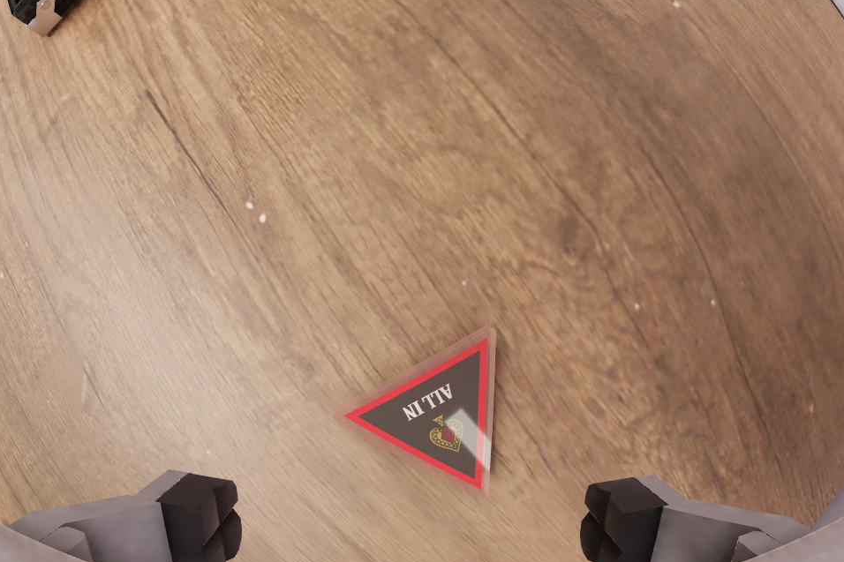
(1) how should the end effector move to reach the spot at pixel <23, 237>, relative to itself
Report lengths in inches. Return JSON. Positive means right and up and forward.
Solution: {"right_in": -7.8, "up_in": 2.8, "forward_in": 3.3}
